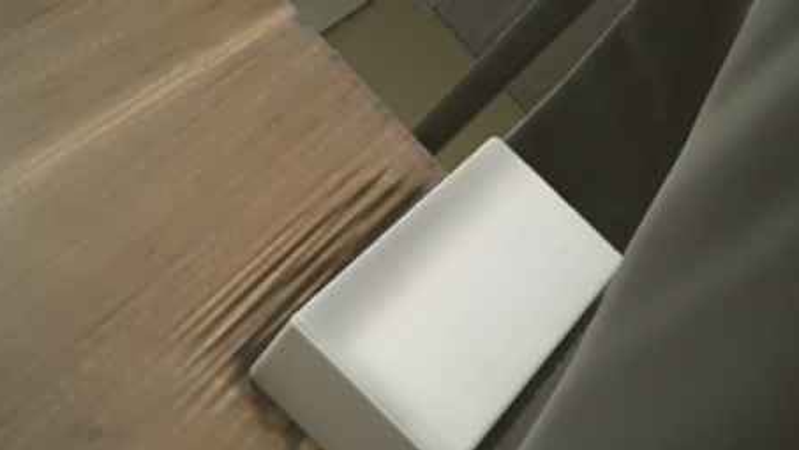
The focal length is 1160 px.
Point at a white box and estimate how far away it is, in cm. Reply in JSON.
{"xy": [487, 306], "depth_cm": 42.5}
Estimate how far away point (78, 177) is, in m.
0.420
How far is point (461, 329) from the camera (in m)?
0.414
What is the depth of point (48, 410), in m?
0.373
